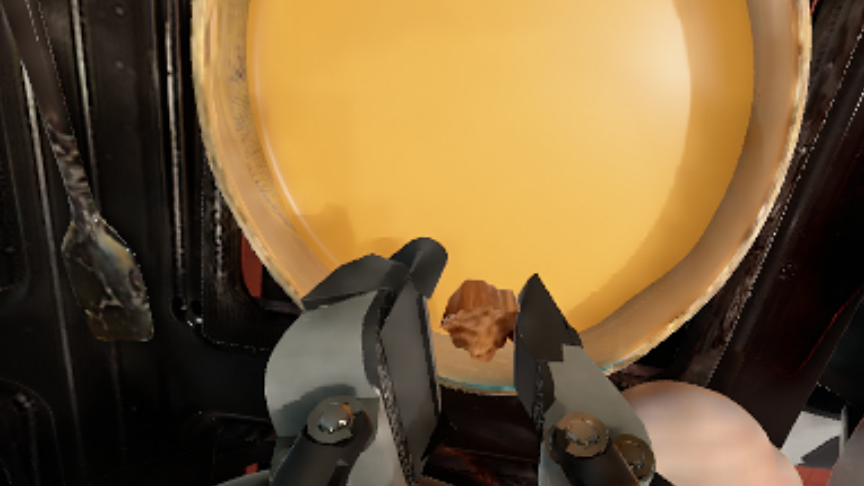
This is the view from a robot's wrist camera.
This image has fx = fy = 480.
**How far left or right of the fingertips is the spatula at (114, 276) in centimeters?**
Probably 20.0 cm to the left.

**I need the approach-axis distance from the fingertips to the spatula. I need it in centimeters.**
10.8 cm more.

